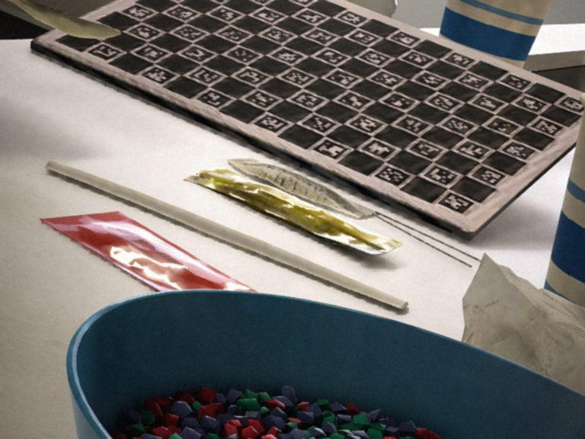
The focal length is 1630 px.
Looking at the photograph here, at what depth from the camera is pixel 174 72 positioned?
0.96 m

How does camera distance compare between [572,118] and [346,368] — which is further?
[572,118]

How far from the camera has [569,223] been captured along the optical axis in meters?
0.66

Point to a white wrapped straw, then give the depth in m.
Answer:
(161, 207), 0.732 m

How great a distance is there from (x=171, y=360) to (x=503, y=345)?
0.587 feet

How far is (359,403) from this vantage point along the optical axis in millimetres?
455

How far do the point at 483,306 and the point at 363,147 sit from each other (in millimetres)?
341

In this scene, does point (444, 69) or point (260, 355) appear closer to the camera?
point (260, 355)

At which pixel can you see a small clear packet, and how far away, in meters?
(254,168), 0.858 meters

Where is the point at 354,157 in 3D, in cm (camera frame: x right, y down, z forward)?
(3.5, -3.5, 90.8)

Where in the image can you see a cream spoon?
(65, 24)

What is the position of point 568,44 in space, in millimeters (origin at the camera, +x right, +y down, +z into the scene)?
(327, -207, 1933)

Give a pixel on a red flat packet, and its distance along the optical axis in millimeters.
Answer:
(159, 269), 651 millimeters

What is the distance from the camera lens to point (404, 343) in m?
0.46

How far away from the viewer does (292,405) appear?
44.0cm

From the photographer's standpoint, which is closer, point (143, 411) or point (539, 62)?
point (143, 411)

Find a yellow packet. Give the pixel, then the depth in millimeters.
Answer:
(212, 177), 810 millimeters

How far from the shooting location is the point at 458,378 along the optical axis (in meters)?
0.46

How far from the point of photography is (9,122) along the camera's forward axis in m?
0.80

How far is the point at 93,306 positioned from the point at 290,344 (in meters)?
0.16

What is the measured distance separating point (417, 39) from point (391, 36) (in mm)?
17

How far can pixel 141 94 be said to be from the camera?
945 millimetres
